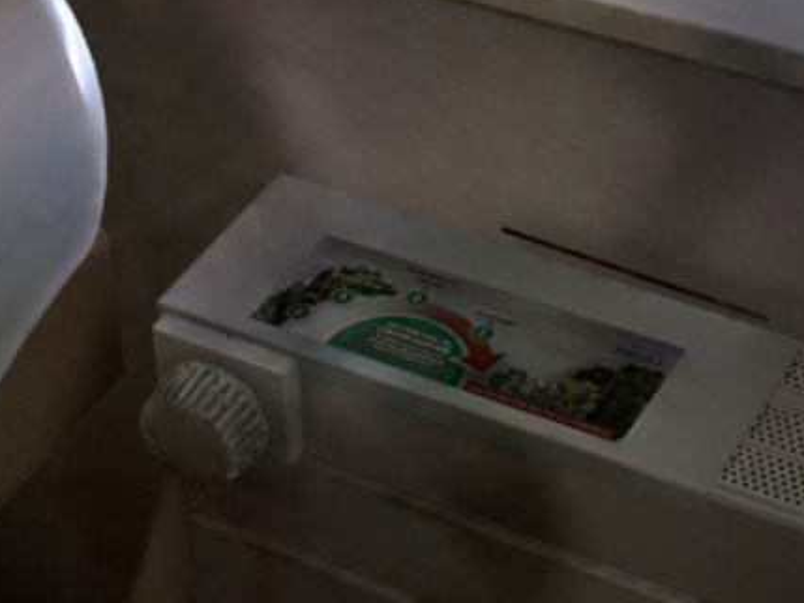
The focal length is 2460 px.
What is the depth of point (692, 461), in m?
1.128
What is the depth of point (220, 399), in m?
1.206
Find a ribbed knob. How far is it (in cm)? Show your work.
Position in the image: (210, 450)
Edges: (159, 385), (244, 469)
Span in the image = sqrt((244 - 159)**2 + (469 - 385)**2) = 120 px
Real span ~ 5.9 cm
Distance = focal length * real span / span in the image = 2460 * 5.9 / 120 = 121.0 cm
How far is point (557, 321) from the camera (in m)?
1.210
